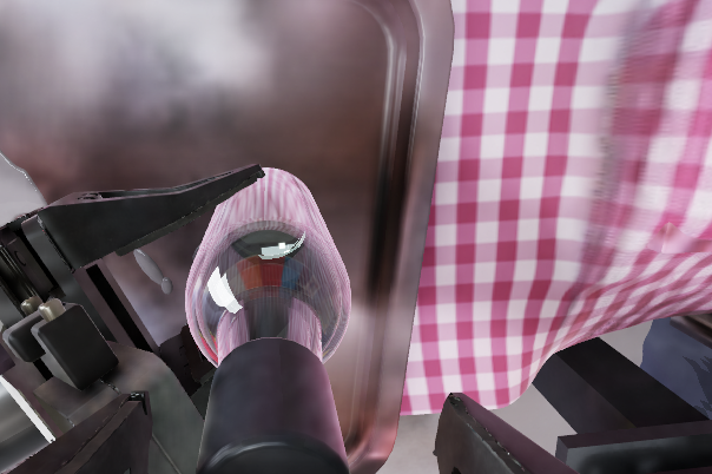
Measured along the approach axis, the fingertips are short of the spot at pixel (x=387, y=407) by 140 millimeters.
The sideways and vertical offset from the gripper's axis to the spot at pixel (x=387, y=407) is 54 millimeters to the right and 135 millimeters down.
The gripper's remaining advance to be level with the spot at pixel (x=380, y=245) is 154 millimeters.
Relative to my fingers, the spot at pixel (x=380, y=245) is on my right.
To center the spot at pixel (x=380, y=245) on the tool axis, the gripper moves 44 millimeters to the right and 36 millimeters down.
